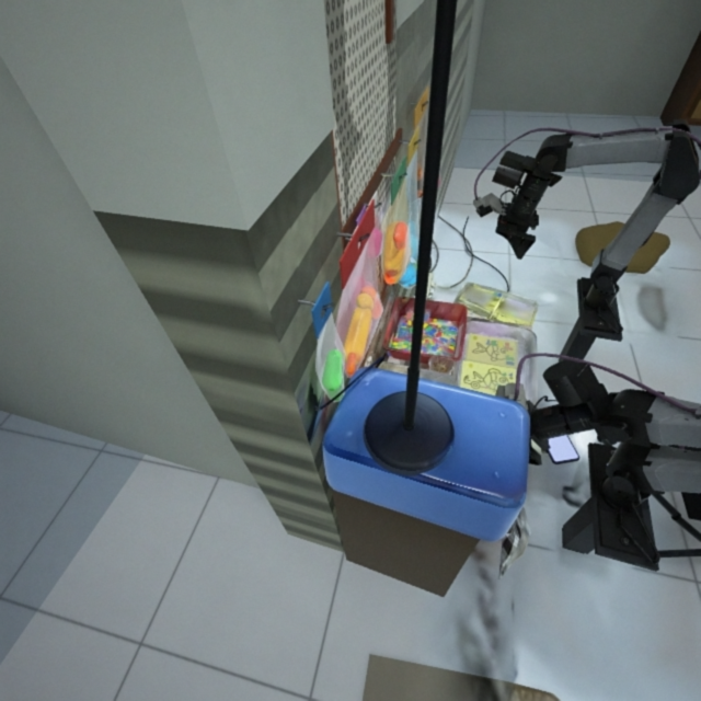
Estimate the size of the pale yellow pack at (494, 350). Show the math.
Real size ≈ 12.5 cm
Endpoints: (465, 347), (517, 354)
Size in the image = √((517 - 465)² + (354 - 347)²) = 52 px
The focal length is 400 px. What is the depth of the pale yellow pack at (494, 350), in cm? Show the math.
Distance from the camera = focal length × real size / size in the image = 400 × 12.5 / 52 = 96.2 cm
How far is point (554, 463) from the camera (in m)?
1.095
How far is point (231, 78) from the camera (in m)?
0.256
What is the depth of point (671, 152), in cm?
77.7
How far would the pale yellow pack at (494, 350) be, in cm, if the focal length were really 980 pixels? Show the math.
Distance from the camera = focal length × real size / size in the image = 980 × 12.5 / 52 = 235.6 cm
